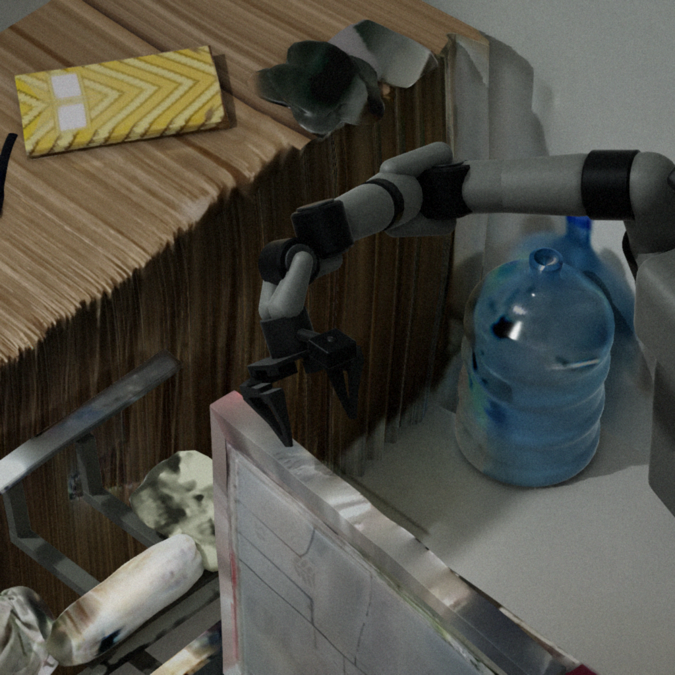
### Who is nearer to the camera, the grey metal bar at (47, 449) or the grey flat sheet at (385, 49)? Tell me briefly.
Pretty sure it's the grey metal bar.

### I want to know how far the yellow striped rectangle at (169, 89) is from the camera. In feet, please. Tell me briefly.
Looks like 13.2 feet.

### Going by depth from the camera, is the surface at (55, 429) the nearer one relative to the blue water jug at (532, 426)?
yes

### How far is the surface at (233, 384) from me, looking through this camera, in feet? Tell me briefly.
I'd say 13.7 feet.

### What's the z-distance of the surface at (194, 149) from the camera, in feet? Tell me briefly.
I'd estimate 13.0 feet.

